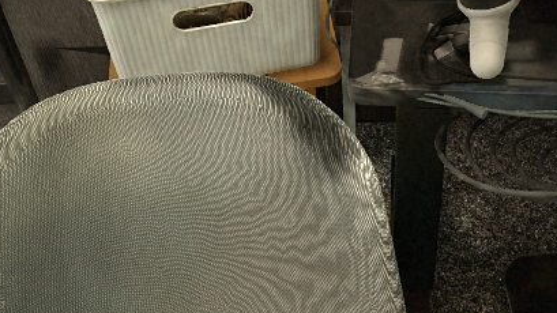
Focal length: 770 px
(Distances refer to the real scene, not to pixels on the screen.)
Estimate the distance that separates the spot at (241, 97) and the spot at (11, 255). 28.0 cm
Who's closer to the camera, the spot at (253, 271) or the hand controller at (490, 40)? the hand controller at (490, 40)
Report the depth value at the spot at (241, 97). 76.0 cm
